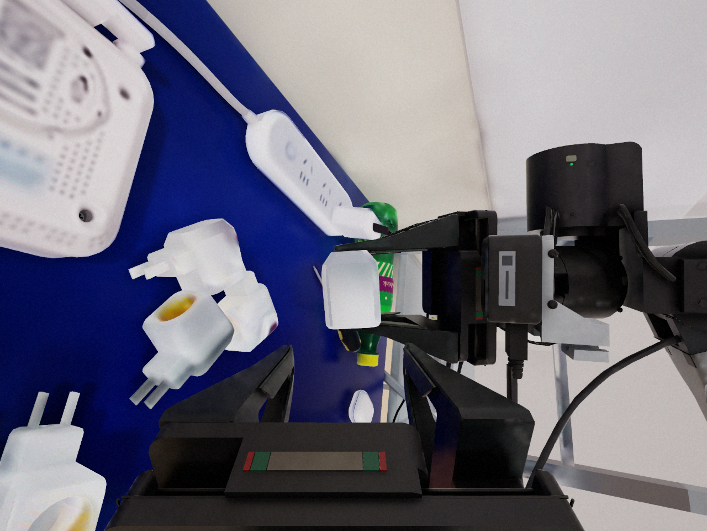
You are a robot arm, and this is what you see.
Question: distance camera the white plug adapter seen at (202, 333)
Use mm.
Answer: 240 millimeters

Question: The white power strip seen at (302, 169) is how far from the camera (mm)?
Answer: 363 millimeters

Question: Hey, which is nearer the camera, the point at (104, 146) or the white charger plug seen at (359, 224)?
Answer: the point at (104, 146)

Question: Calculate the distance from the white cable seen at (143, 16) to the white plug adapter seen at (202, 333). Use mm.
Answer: 213 millimeters

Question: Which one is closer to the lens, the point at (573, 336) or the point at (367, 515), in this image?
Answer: the point at (367, 515)

